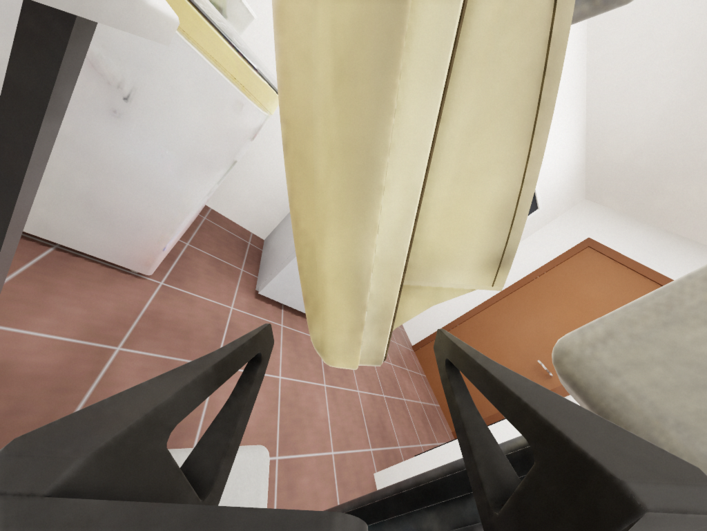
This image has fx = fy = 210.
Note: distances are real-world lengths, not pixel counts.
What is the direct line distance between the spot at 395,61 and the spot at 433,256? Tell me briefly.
5.6 cm
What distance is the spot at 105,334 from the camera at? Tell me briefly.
Close to 66.5 cm.
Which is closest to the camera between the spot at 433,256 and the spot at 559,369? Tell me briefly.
Should be the spot at 433,256.
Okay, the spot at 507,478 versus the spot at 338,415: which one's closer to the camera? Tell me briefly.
The spot at 507,478 sits closer.
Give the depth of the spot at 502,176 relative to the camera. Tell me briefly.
6.6 cm, roughly.
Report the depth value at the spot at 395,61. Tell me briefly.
Approximately 4.8 cm.
